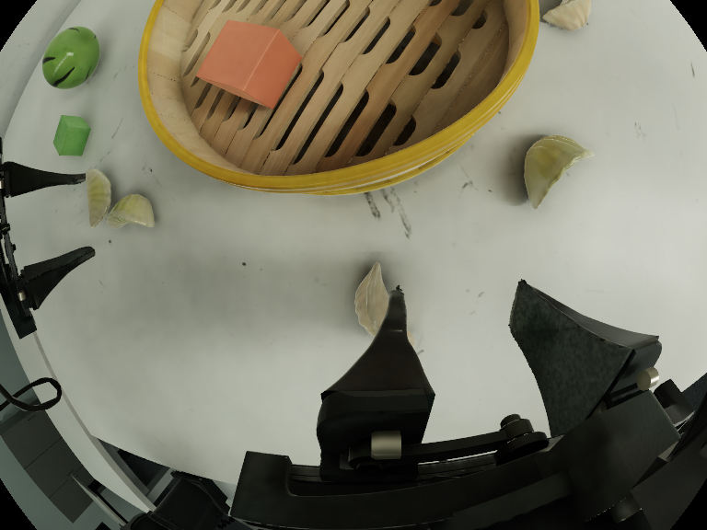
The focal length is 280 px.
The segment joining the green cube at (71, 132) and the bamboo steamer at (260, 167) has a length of 26.3 cm.
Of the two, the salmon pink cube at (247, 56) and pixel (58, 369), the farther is pixel (58, 369).
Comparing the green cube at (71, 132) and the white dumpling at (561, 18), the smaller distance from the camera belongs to the white dumpling.
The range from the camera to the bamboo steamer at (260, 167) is 14.7 cm.
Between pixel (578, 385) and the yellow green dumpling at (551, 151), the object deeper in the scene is the yellow green dumpling at (551, 151).
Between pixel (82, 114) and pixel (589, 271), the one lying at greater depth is pixel (82, 114).
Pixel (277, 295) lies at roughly 19.5 cm from the camera.
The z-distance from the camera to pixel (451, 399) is 19.3 cm.
